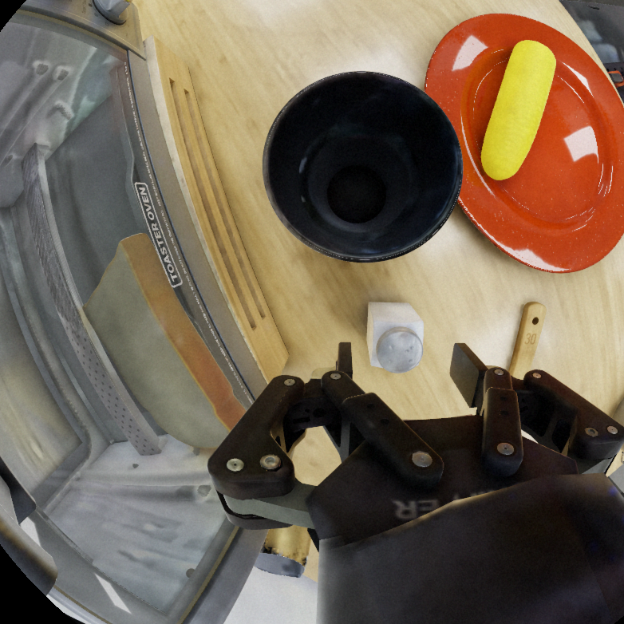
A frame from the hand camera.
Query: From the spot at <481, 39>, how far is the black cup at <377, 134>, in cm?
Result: 17.3
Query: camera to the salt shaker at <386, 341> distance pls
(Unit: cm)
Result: 18.3
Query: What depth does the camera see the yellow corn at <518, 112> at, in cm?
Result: 14.5
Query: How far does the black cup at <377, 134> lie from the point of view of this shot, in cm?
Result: 13.9
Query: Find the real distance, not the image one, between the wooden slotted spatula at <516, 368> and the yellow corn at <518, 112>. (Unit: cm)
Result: 23.0
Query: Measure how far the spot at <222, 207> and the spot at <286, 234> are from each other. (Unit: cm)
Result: 5.8
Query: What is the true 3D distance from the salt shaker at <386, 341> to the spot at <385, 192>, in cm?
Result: 11.6
